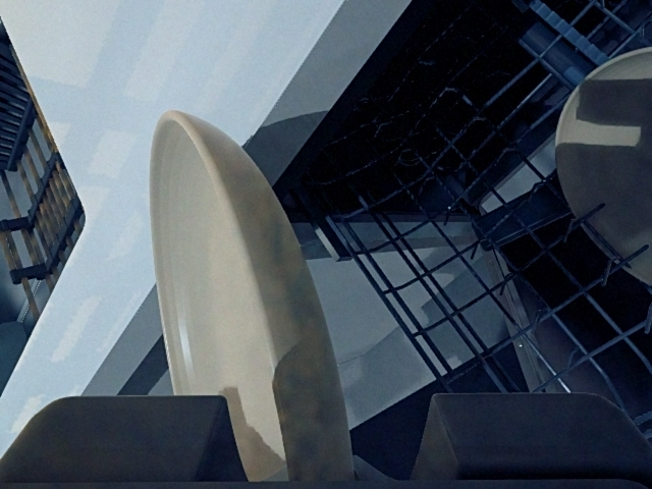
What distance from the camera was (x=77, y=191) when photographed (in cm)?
38.5

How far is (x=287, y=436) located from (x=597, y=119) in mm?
385

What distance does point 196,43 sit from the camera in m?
0.279

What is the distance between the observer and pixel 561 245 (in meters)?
0.607

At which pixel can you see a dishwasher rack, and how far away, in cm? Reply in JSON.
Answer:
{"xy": [559, 55], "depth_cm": 43.7}

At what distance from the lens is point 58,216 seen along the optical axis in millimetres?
620

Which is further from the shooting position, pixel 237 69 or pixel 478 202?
pixel 478 202

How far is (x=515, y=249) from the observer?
0.679 metres

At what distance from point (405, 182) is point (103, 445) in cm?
74.5

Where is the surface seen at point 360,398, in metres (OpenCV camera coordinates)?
(0.091, 0.411, 1.252)

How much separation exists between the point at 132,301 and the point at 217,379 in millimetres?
122

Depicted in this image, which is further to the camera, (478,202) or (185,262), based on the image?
(478,202)

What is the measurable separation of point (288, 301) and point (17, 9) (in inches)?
20.09

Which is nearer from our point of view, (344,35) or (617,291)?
(344,35)

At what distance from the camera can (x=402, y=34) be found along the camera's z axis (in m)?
0.298

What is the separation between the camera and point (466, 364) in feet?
2.075

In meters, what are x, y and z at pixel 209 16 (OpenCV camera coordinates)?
(-0.067, -0.131, 0.271)

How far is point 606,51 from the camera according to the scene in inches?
29.09
